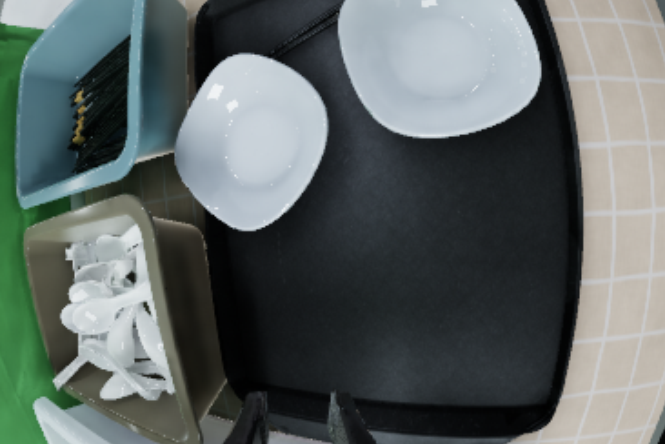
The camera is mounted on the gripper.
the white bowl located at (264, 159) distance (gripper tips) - 7.6 inches
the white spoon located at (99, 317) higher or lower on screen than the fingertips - Higher
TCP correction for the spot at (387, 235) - Right 2.6 inches, up 0.8 inches
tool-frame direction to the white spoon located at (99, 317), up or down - Down
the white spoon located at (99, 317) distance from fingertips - 11.4 inches
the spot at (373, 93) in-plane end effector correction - Right 1.9 inches, up 4.6 inches
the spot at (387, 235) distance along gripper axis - 5.0 inches
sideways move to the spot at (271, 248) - Left 0.8 inches
